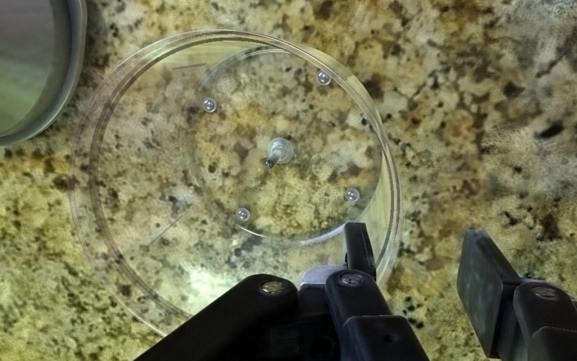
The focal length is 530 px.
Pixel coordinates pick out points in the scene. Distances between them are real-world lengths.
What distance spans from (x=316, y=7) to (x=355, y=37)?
0.085 ft

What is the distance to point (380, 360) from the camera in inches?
3.43

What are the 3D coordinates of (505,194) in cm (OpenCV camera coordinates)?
(11.8, 0.7, 28.6)

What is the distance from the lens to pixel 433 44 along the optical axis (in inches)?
10.67

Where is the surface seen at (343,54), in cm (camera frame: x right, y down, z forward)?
(2.9, -6.7, 28.1)

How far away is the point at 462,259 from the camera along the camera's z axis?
165 millimetres

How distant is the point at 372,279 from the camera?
123 mm

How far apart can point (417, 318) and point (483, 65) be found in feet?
0.496

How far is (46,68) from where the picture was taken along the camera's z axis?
0.885ft

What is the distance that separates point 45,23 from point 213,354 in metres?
0.227

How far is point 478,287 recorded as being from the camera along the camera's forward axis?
0.147 meters

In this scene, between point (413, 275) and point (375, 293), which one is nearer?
point (375, 293)

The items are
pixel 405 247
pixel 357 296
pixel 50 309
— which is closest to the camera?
pixel 357 296

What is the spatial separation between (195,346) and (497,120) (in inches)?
9.00

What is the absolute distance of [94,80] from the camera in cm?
31.3

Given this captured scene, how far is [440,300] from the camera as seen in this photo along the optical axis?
0.311m

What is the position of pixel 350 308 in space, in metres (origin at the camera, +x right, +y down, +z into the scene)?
(0.013, 0.027, 0.110)

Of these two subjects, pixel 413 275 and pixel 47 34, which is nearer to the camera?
pixel 47 34

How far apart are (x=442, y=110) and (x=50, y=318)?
29.9cm

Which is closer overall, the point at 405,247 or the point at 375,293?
the point at 375,293

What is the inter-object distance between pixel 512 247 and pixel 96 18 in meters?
0.269

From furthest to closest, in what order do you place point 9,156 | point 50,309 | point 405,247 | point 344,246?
point 50,309 > point 9,156 > point 405,247 > point 344,246

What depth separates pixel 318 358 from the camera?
0.394 feet
